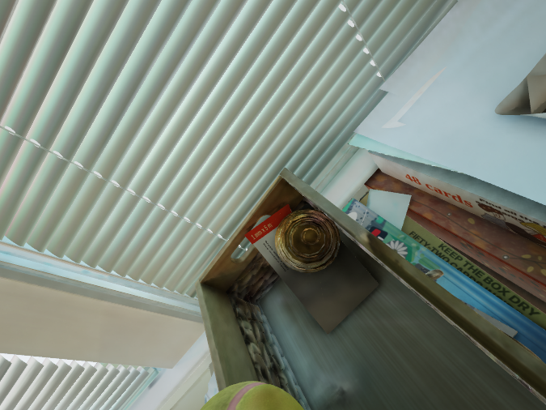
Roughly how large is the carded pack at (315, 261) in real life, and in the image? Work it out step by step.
Physical size: about 14.1 cm
Endpoints: (275, 213), (355, 307)
Apparent size = sqrt((355 - 275)^2 + (307 - 213)^2) = 123 px
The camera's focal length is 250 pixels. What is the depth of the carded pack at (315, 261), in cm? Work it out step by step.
Depth = focal length * physical size / apparent size = 250 * 14.1 / 123 = 28.7 cm
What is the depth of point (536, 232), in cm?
19.5
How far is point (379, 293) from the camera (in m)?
0.272
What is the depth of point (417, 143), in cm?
25.5
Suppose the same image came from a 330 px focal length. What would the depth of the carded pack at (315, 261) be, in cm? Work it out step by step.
Depth = focal length * physical size / apparent size = 330 * 14.1 / 123 = 37.8 cm
